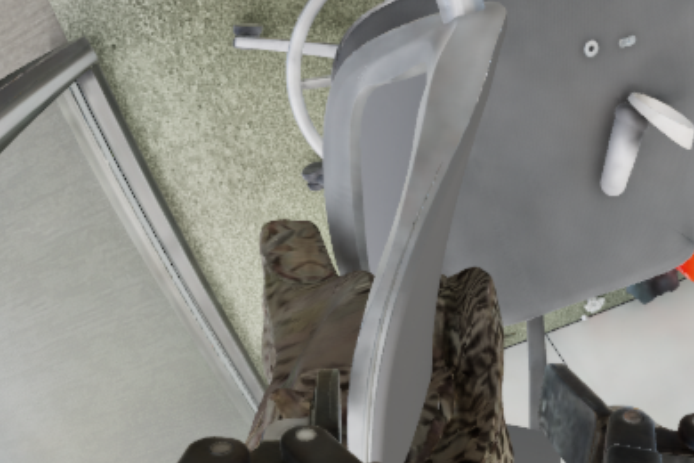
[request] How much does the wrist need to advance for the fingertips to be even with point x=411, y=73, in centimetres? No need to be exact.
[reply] That'd be 21 centimetres.
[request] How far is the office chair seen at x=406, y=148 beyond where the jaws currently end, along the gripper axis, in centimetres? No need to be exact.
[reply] About 22 centimetres.
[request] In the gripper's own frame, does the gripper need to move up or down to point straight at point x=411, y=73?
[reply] Go up.
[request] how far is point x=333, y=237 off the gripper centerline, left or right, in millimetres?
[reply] From here, 35 millimetres left.
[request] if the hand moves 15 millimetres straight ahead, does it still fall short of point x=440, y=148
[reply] Yes
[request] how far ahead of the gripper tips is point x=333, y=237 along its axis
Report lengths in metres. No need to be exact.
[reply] 0.29 metres along the approach axis.
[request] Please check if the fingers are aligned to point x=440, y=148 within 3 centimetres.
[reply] No
